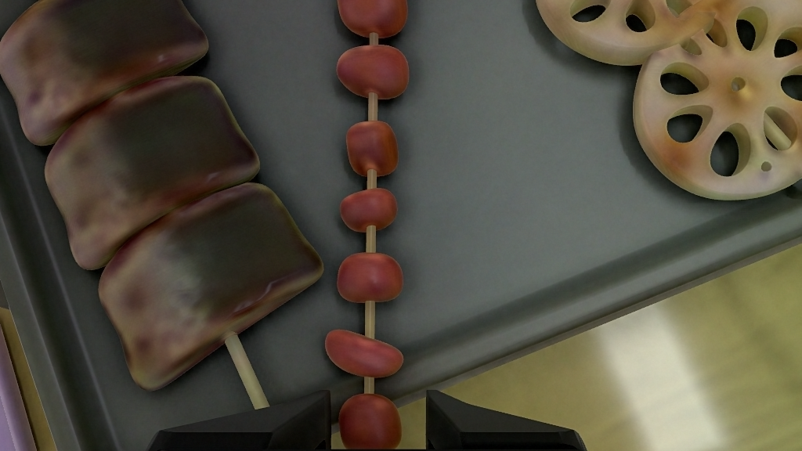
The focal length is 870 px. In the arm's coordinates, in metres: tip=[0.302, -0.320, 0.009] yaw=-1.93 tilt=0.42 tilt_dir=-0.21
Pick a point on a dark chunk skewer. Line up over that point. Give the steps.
Dark chunk skewer: at (170, 272)
Where the gripper would land: (381, 412)
Gap right in the picture: about -0.052 m
Gap up in the picture: about 0.035 m
Picture right, in the arm's axes = (cos(yaw), sin(yaw)) = (cos(-1.93), sin(-1.93)) = (-0.352, -0.936)
Picture up, in the arm's axes = (-sin(yaw), cos(yaw)) = (0.936, -0.352)
Move = gap right * picture right + gap up * picture up = -0.052 * (-0.352, -0.936) + 0.035 * (0.936, -0.352) = (0.051, 0.036) m
New position = tip + move = (0.302, -0.320) + (0.051, 0.036) = (0.353, -0.284) m
Distance to move = sqrt(0.051^2 + 0.036^2) = 0.062 m
Lined up before the move (within 0.02 m)? 0.062 >= 0.02, so no
